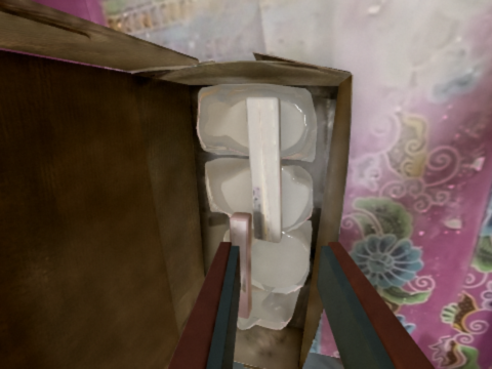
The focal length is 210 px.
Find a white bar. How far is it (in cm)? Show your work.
Pixel: (268, 180)
Endpoints: (262, 96), (265, 240)
Apparent span = sqrt((265 - 262)**2 + (240 - 96)**2) = 144 px
Physical span ~ 9.5 cm
Depth = focal length * physical span / apparent span = 210 * 9.5 / 144 = 13.9 cm
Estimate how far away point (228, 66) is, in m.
0.108
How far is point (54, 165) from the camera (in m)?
0.085
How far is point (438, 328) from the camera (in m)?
0.173
